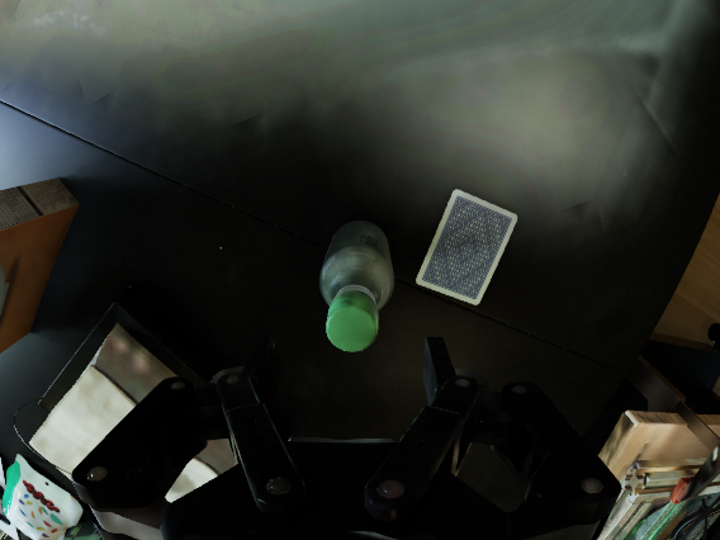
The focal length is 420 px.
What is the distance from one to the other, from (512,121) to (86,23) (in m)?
0.413

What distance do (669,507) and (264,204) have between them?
1.918 ft

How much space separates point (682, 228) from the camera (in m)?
0.345

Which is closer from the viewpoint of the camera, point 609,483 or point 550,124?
point 609,483

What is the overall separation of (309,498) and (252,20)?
0.346m

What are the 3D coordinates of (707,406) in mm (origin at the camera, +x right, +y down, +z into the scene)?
(1243, 519, 1100)

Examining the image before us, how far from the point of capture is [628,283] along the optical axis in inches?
14.33

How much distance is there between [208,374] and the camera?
0.374m

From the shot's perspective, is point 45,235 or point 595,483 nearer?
point 595,483

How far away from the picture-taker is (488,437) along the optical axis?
0.131 m

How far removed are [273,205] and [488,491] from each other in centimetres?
40.6

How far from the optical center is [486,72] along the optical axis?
1.022 ft

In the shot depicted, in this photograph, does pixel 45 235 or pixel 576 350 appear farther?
pixel 576 350

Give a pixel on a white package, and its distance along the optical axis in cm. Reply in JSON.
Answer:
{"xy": [37, 498], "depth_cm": 47.9}

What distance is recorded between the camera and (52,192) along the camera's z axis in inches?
12.79

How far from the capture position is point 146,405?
118 mm

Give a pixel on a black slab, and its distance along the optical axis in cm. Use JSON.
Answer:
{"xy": [171, 344], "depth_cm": 36.0}

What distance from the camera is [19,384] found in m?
0.426

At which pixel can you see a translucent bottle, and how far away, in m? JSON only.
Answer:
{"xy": [353, 242], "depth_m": 0.267}

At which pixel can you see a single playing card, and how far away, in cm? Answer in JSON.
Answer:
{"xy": [463, 230], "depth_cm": 35.0}

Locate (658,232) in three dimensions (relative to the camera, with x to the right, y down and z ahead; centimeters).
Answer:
(29.9, -3.3, 34.8)
